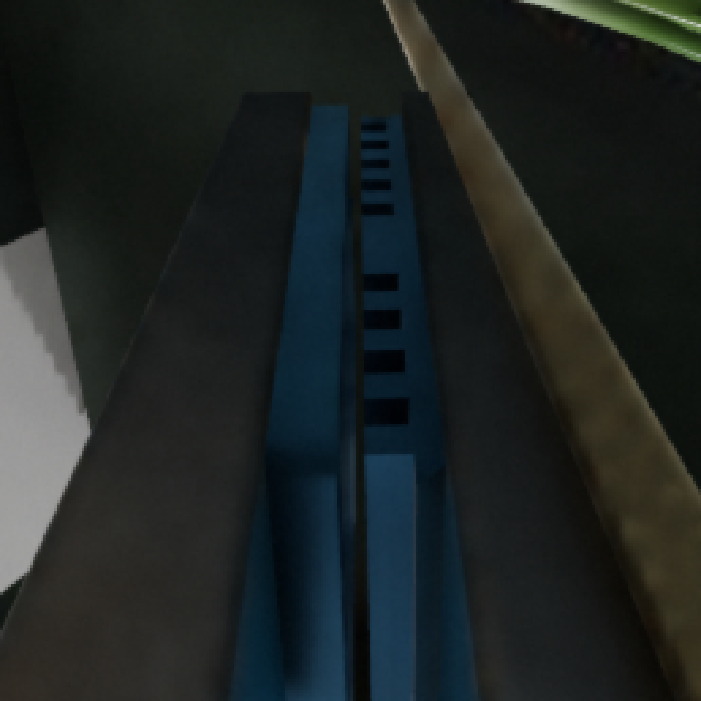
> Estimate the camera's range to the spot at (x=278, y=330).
roughly 1.8 in
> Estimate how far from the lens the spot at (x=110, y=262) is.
roughly 41.3 in
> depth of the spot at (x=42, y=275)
roughly 47.9 in
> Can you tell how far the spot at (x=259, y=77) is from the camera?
roughly 31.5 in
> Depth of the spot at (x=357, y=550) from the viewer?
roughly 40.7 in
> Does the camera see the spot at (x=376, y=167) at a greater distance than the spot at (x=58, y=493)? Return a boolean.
false
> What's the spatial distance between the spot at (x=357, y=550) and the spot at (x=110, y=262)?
roughly 16.4 in
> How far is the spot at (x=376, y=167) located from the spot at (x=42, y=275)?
roughly 47.9 in
